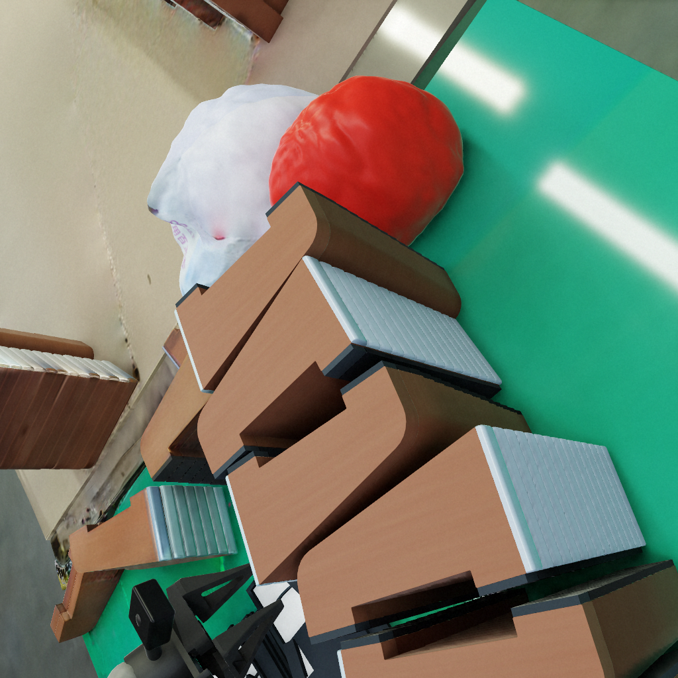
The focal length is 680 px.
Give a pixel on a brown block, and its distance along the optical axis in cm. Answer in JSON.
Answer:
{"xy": [275, 494], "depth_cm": 45.4}

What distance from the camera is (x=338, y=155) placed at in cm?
58.1

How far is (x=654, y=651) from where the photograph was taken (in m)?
0.391

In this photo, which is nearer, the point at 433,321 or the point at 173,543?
the point at 433,321

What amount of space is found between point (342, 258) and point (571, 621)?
0.286 meters

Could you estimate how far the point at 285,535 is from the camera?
443 mm

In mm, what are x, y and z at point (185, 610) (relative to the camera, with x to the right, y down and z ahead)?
(-146, 259, 645)

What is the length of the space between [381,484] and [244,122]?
15.37 inches

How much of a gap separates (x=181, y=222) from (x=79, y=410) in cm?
34.1

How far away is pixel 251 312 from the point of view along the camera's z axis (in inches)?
19.68

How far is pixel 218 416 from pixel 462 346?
0.226 m

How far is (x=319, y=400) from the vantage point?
1.642 ft

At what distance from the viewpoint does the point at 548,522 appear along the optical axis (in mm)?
387

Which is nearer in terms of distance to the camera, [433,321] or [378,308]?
[378,308]

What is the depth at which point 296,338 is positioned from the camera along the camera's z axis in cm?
46.8

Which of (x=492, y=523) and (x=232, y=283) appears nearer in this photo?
(x=492, y=523)

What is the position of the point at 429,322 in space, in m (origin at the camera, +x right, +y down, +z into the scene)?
(0.077, -0.014, 0.577)

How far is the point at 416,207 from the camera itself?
2.109 ft
